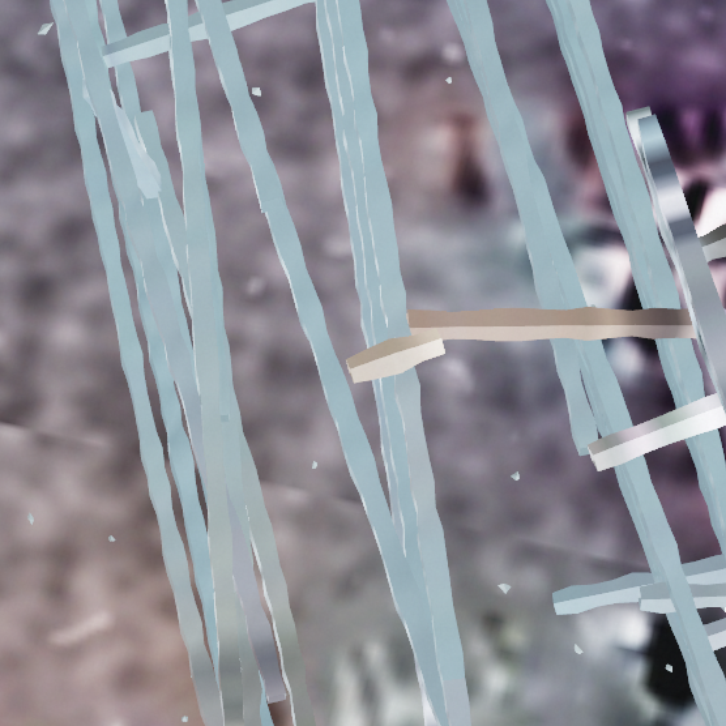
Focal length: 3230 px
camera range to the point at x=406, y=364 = 563 millimetres
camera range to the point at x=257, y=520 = 672 millimetres
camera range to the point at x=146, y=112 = 713 millimetres
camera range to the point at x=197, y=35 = 690 millimetres
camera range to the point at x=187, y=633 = 679 millimetres
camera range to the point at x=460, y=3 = 667 millimetres
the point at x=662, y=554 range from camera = 629 millimetres
